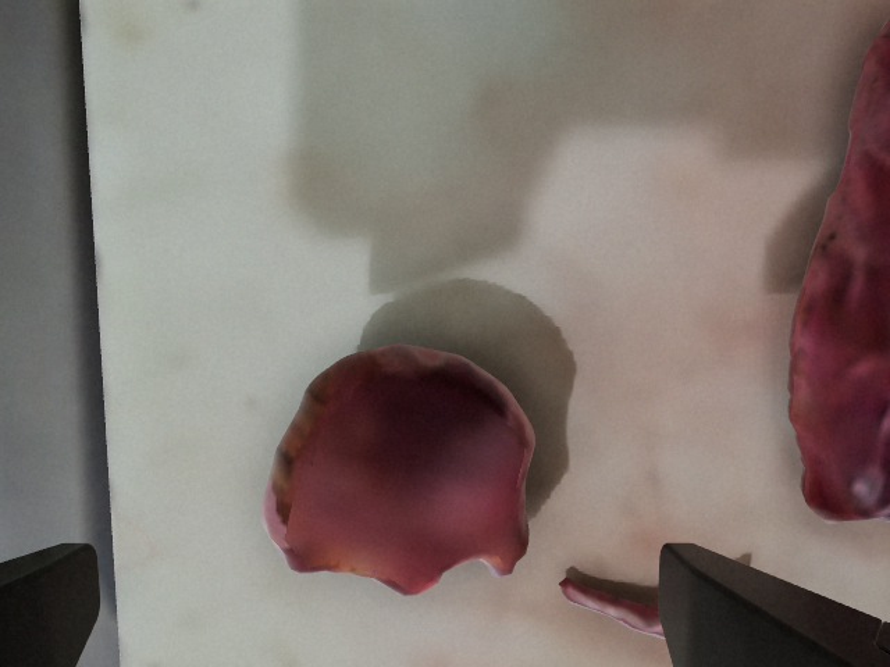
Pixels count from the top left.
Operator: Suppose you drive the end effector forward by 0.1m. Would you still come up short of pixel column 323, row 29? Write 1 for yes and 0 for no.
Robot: 0
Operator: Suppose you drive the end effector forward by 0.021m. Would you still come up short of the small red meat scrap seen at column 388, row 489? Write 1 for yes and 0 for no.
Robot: 1
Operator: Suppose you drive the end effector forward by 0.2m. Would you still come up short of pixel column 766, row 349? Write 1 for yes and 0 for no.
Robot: 0
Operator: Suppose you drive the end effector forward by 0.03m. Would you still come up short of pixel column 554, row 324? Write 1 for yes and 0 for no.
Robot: 1
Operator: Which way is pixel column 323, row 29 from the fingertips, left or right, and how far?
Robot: Maybe 0.016m to the left.
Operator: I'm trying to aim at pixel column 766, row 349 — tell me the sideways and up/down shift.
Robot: Go 0.078m to the right and 0.019m up.
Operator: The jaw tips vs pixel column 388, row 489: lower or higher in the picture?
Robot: In the picture, the jaw tips appear lower than pixel column 388, row 489.
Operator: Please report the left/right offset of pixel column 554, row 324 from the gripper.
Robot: 0.032m to the right, roughly.
